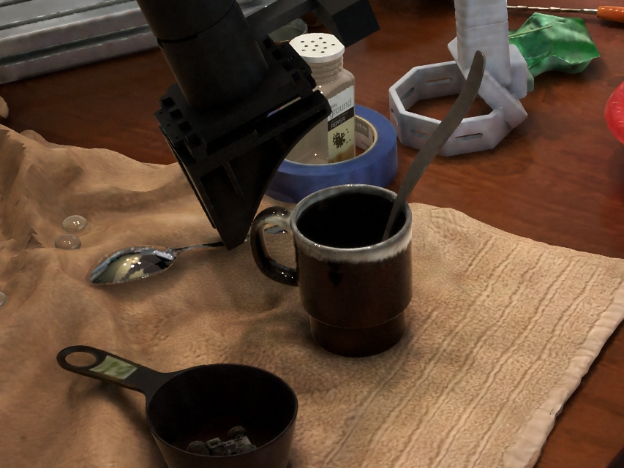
Operator: How far does the camera sit from the dark brown mug at column 350, row 265?
(A) 106.6 centimeters
(B) 174.5 centimeters
Robot: (A)
Operator: What's nearer the camera in this picture, the spot at pixel column 326, row 173 or the silver spoon at column 468, row 91?
(A) the spot at pixel column 326, row 173
(B) the silver spoon at column 468, row 91
Robot: (B)
Operator: Give me the depth of the spot at pixel column 52, row 90.
(A) 76.8 centimeters
(B) 490.1 centimeters
(C) 142.4 centimeters
(D) 264.2 centimeters
Robot: (C)
Operator: How much distance separates the camera from the spot at pixel column 13, row 371?
(A) 62.1 centimeters
(B) 112.3 centimeters
Robot: (B)
Operator: checking depth order, the spot at pixel column 513, row 173 or the spot at pixel column 206, row 4 nearer the camera?
(A) the spot at pixel column 513, row 173
(B) the spot at pixel column 206, row 4
Robot: (B)
Operator: what is distance between the dark brown mug at column 350, row 265 and the silver spoon at column 468, row 91
(A) 12.6 centimeters
(B) 28.5 centimeters
(C) 18.9 centimeters
(D) 42.9 centimeters
Robot: (A)
Operator: From the viewpoint of this shot, is the spot at pixel column 243, row 310 under 80 centimeters away?
(A) Yes
(B) No
Robot: (B)
Operator: From the camera, how far is the spot at pixel column 328, row 397?
(A) 157.5 centimeters
(B) 108.0 centimeters
Robot: (B)
